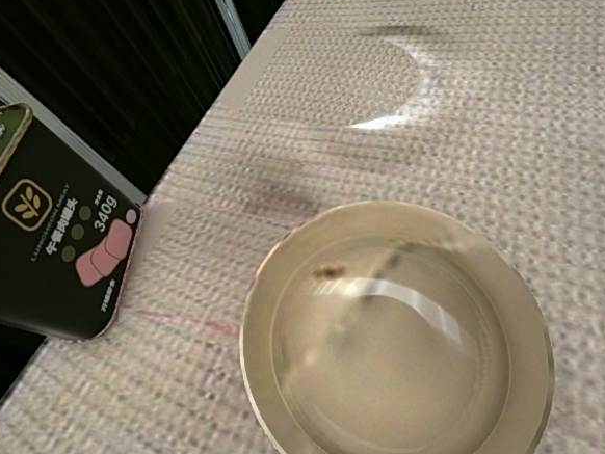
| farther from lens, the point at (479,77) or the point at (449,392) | The point at (479,77). |
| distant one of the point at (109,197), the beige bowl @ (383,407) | The point at (109,197). |
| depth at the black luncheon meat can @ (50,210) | 189mm. |
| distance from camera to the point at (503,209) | 211mm. |
